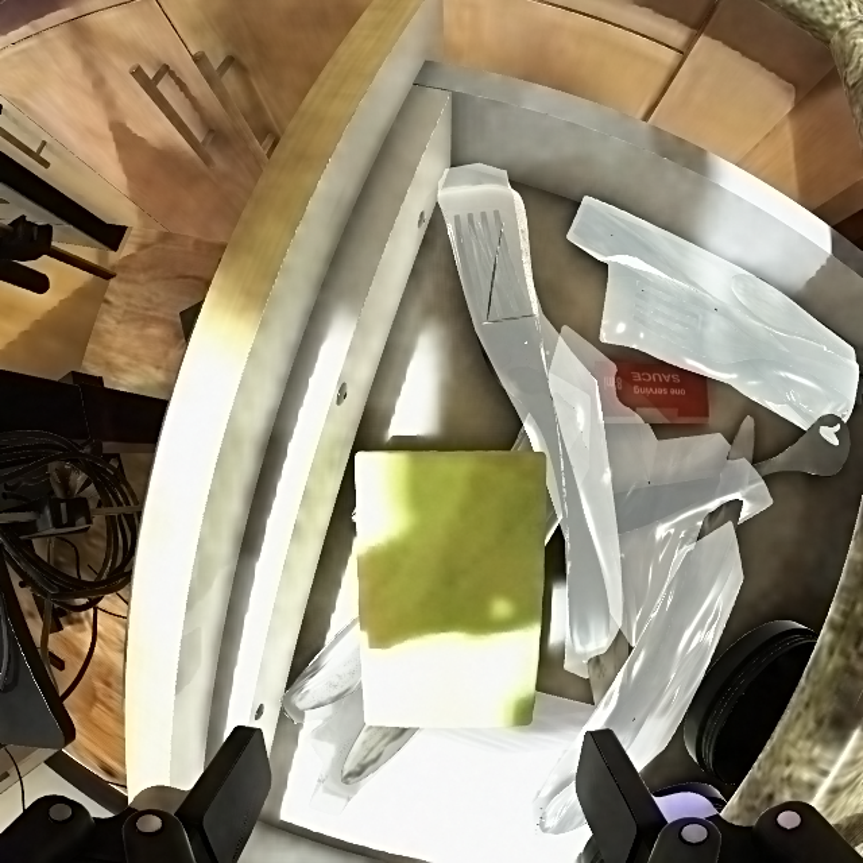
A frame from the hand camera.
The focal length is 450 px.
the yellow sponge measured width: 0.067 meters
